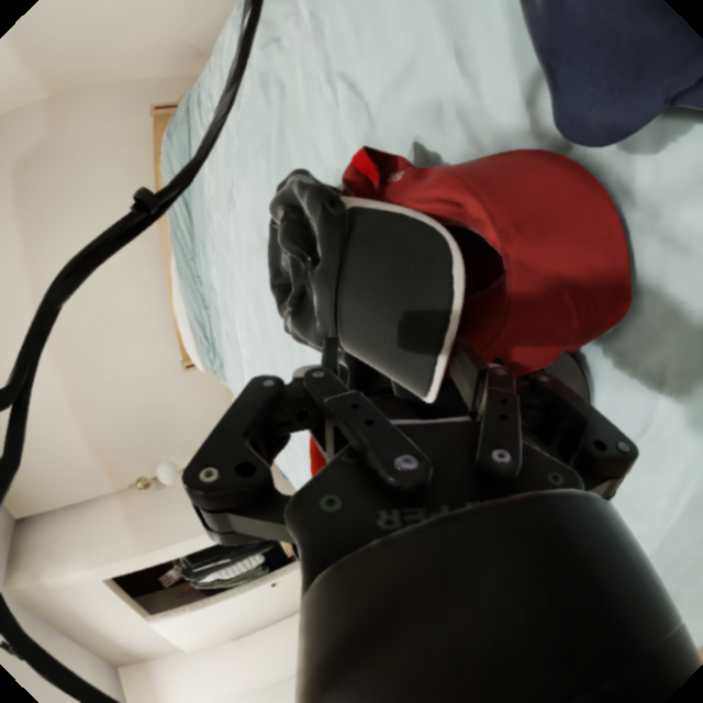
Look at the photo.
**Quick check: how far is the black cap located at (381, 272) from point (602, 282)? (Unit: cm) No need to be exact. Reply in plain English.**
~13cm

**How far is it from point (629, 505) over to point (393, 44)? (Unit: cm) No need to be exact. Reply in plain English.**
40cm

**Along the camera's viewing axis, how much farther is point (229, 212) than point (393, 44)? (Unit: cm) No need to be exact. Reply in plain English.**
Looks like 56cm.

